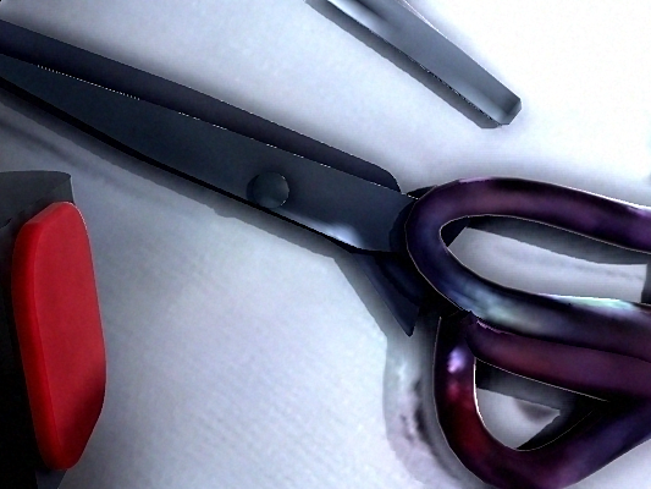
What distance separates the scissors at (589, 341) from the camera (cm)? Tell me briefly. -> The depth of the scissors at (589, 341) is 23.5 centimetres.
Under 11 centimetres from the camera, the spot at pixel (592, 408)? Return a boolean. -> False
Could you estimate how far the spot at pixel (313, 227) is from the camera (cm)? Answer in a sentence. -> From the lens, the spot at pixel (313, 227) is about 24.7 centimetres away.
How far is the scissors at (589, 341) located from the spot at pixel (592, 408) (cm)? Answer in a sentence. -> The scissors at (589, 341) and the spot at pixel (592, 408) sit about 3.2 centimetres from each other.
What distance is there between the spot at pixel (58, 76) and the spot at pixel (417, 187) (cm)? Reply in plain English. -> Straight-line distance, the spot at pixel (58, 76) to the spot at pixel (417, 187): 12.7 centimetres.
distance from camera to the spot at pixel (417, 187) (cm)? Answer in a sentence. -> The picture puts the spot at pixel (417, 187) at a depth of 25.1 centimetres.
